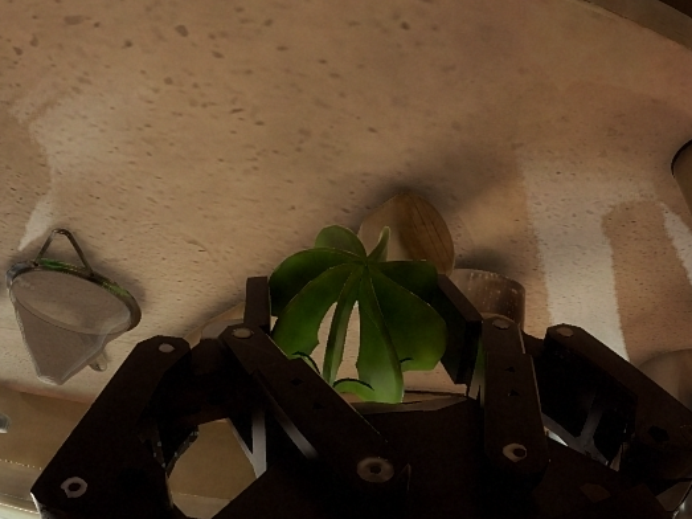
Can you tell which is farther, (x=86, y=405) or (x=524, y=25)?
(x=86, y=405)

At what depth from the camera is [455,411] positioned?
100 millimetres

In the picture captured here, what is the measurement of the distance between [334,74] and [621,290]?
23.2cm

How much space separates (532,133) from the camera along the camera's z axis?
180 mm

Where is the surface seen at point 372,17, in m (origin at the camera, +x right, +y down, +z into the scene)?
(0.010, -0.073, 0.140)

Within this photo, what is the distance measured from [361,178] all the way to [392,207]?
0.020 metres

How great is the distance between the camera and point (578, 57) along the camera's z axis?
14.8 centimetres

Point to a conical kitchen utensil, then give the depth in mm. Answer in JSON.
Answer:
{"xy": [99, 313], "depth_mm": 273}

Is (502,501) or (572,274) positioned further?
(572,274)

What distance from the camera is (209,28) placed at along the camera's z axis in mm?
141

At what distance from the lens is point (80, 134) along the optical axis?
0.177 metres

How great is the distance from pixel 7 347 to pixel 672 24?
564mm

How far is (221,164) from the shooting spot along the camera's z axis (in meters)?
0.198

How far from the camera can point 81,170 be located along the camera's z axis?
196 millimetres

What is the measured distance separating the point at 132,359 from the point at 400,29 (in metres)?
0.122

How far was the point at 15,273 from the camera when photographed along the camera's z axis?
0.862 feet

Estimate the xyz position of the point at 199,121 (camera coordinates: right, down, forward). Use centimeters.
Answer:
(-5.4, -5.3, 17.6)

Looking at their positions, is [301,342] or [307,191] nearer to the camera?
[301,342]
